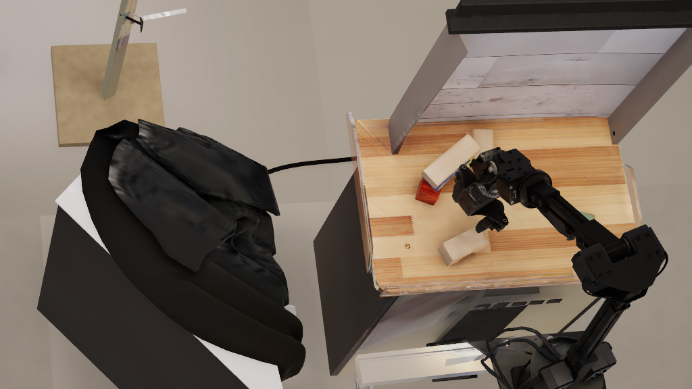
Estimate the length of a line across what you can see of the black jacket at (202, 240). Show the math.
Actual size ≈ 24.8 cm
Endpoints: (164, 314), (247, 157)
Apparent size = √((247 - 164)² + (314 - 157)²) = 178 px
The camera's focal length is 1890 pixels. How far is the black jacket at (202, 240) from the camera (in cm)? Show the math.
Distance = focal length × actual size / apparent size = 1890 × 24.8 / 178 = 263.3 cm
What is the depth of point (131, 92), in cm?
320.3
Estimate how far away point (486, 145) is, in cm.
270.6
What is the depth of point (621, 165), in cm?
275.9
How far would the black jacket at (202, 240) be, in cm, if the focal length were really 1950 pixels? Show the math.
Distance = focal length × actual size / apparent size = 1950 × 24.8 / 178 = 271.7 cm
